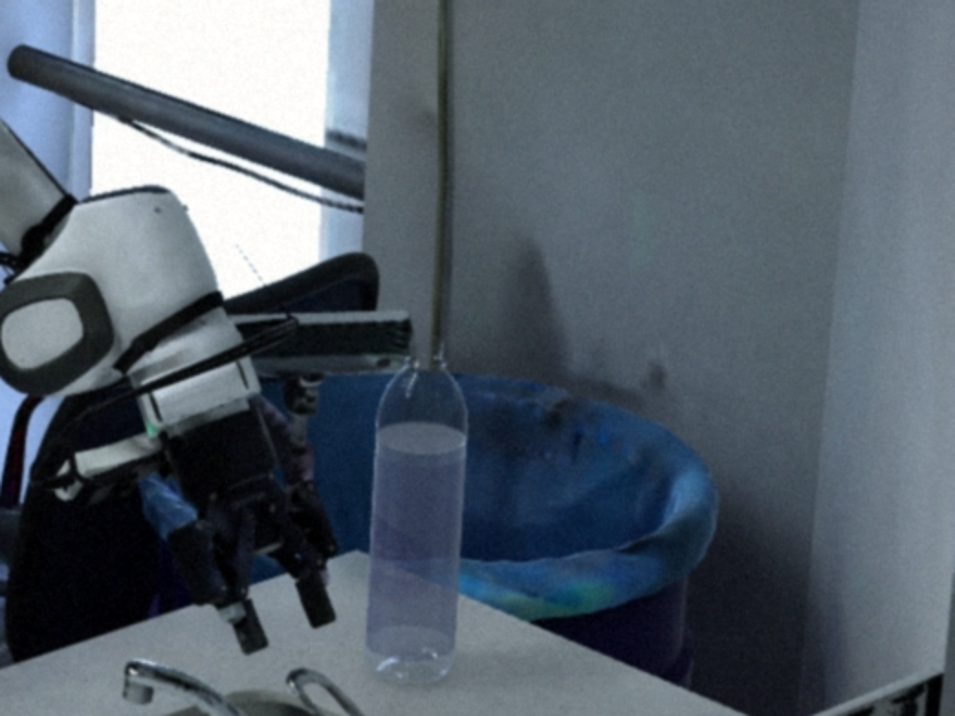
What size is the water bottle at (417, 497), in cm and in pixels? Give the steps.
Physical size ≈ 28.5 cm
Edges: (408, 680), (426, 335)
Size in pixels = sqrt((426 - 408)^2 + (680 - 335)^2) = 345 px
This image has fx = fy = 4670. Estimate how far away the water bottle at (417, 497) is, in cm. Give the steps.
Depth = focal length * physical size / size in pixels = 4670 * 28.5 / 345 = 385.8 cm
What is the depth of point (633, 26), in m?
4.470
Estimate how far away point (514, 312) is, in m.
4.669
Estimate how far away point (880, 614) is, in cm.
394.3
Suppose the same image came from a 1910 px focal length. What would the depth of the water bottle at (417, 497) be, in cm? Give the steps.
Depth = focal length * physical size / size in pixels = 1910 * 28.5 / 345 = 157.8 cm
